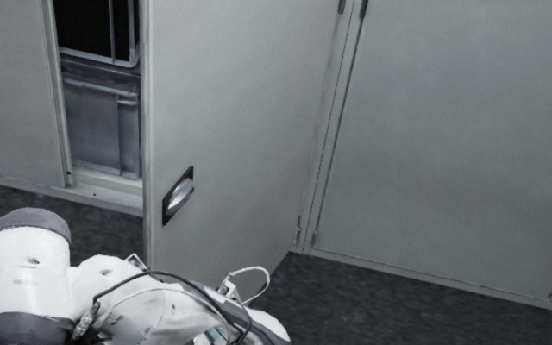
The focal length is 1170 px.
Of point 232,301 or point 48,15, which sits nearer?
point 232,301

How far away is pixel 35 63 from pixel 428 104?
898mm

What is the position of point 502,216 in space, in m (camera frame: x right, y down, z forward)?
(0.538, 0.104, 2.783)

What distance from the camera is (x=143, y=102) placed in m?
1.692

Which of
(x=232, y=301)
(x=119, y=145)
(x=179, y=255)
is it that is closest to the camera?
(x=232, y=301)

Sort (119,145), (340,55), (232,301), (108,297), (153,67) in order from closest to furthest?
(108,297), (153,67), (232,301), (340,55), (119,145)

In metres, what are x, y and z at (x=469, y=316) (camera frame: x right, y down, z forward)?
(0.505, 0.377, 3.056)

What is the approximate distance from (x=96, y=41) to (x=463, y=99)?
844mm

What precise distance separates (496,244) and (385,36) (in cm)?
77.1

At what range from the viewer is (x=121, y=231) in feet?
10.206

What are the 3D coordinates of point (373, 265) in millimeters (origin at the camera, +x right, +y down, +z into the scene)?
(258, 245, 3089)

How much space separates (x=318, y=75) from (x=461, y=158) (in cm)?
42.1

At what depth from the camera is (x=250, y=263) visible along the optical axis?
275.7cm

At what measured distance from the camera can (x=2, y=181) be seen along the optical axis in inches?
123.70

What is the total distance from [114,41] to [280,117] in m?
0.525

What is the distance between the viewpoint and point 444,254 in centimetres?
297.5

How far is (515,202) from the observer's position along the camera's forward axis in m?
2.725

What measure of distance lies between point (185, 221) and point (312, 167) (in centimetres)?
70.0

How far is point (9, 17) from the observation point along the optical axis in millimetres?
2560

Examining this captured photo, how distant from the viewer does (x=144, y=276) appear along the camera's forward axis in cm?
157.8

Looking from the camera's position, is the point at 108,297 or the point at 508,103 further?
the point at 508,103

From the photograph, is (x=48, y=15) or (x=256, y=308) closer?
(x=48, y=15)

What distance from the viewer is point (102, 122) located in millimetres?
2930
